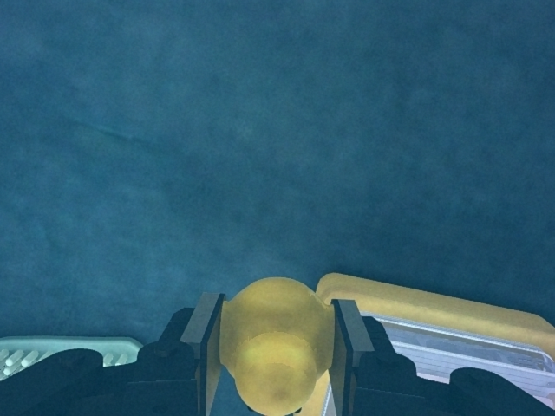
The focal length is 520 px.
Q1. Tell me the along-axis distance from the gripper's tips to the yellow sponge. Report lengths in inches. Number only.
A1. 2.8

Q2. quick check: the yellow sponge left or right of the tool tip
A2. right

